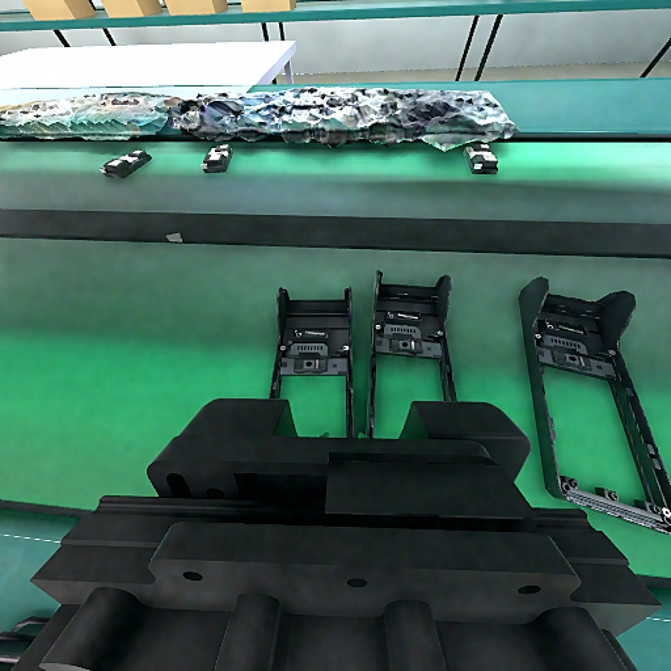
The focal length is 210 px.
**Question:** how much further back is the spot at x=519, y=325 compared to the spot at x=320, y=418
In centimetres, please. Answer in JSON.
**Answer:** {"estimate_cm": 4}

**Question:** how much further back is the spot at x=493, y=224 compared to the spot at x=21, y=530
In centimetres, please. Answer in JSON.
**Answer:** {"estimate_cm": 15}

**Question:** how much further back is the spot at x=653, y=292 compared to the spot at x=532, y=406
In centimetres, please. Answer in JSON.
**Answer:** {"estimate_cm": 5}

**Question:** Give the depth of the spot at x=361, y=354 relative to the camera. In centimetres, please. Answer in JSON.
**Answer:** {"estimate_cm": 20}

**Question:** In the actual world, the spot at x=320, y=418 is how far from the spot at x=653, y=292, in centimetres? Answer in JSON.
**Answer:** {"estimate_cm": 38}

